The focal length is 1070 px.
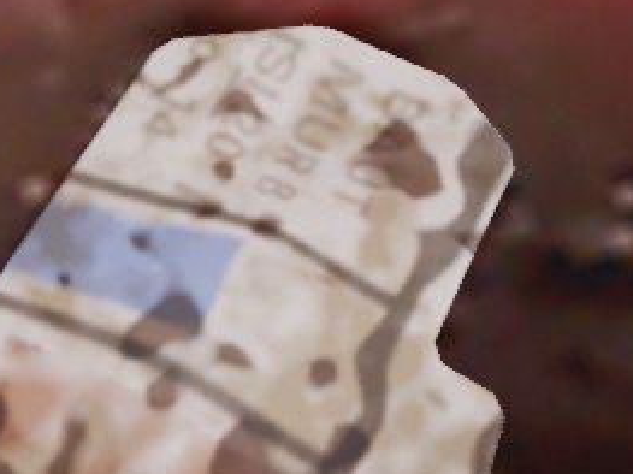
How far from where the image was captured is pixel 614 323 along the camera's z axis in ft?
0.49

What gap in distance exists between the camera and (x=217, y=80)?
0.513ft

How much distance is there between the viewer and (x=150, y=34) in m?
0.16

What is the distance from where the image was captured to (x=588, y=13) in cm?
16.8

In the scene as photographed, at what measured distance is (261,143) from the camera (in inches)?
6.02

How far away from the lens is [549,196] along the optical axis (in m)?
0.16

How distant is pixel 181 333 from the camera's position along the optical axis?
5.47 inches

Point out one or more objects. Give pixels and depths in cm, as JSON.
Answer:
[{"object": "stained paper scrap", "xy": [268, 215], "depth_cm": 14.5}]

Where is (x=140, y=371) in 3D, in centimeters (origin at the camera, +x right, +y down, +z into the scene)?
(-2.3, 1.8, 13.8)

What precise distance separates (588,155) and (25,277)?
8.2 cm

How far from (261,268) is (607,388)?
0.05 meters

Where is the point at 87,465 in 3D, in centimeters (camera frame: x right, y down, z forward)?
(-2.9, 2.9, 13.3)

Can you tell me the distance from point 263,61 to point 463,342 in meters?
0.05

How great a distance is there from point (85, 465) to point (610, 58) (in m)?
0.10

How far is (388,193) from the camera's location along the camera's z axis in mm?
149
